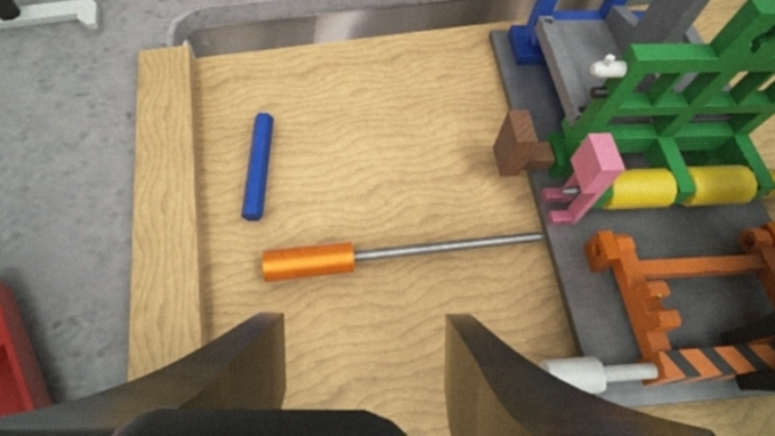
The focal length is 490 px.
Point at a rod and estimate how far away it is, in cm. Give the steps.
Pixel: (305, 263)
Endpoints: (262, 266), (545, 234)
Apparent size = √((545 - 262)² + (266 - 234)²) = 285 px
Real size ≈ 16.1 cm
Distance from the camera = focal length × real size / apparent size = 490 × 16.1 / 285 = 27.7 cm
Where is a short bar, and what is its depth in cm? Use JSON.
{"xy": [255, 195], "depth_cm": 28.3}
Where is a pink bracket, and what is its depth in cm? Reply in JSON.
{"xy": [590, 155], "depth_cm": 24.8}
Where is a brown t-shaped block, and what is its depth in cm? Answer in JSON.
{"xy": [513, 140], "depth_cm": 27.6}
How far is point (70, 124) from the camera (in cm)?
30.5
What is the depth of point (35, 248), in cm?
26.1
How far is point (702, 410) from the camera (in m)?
0.248
